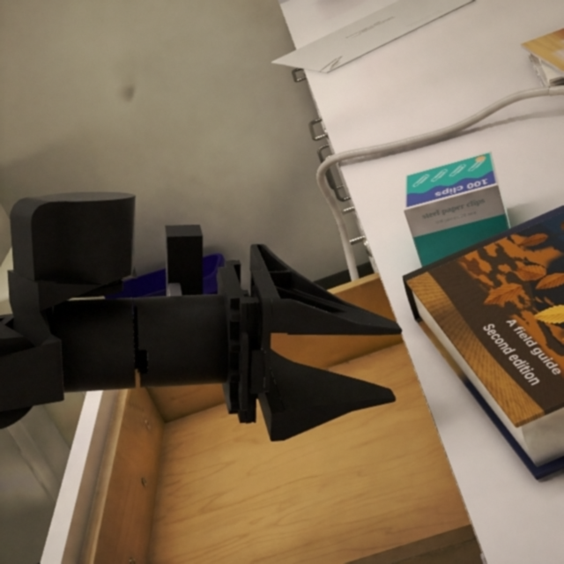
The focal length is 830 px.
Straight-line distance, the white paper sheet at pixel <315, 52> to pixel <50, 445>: 1.0 metres.
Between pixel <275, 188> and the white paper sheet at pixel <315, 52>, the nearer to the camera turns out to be the white paper sheet at pixel <315, 52>.
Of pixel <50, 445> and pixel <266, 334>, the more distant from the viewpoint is pixel <50, 445>.
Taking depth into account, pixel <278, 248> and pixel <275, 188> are 0.2 metres apart.
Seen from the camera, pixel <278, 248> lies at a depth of 2.4 metres.
